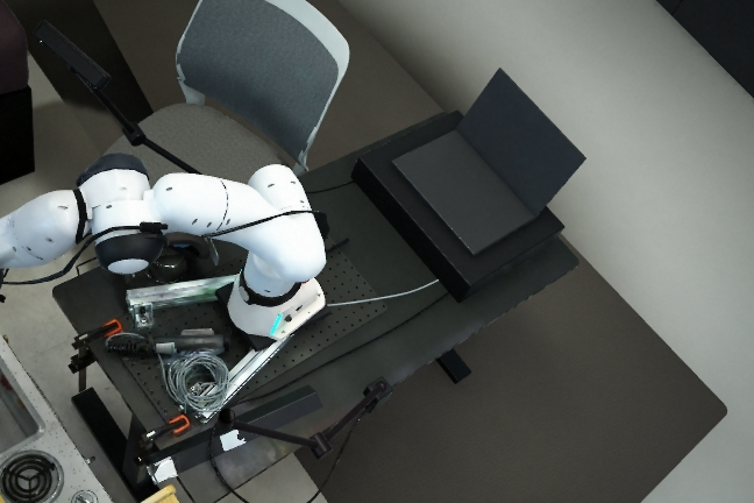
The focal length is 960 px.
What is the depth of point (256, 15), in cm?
256.6
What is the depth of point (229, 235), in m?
1.747
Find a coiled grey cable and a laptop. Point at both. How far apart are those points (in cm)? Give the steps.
Coiled grey cable: at (180, 380), depth ≈ 202.4 cm
Laptop: at (524, 165), depth ≈ 248.9 cm
Offset across the image ≈ 92.0 cm
Depth offset = 248.9 - 202.4 = 46.5 cm
Straight-line distance = √(offset across the image² + depth offset²) = √(92.0² + 46.5²) = 103.1 cm
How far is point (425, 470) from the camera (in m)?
2.888
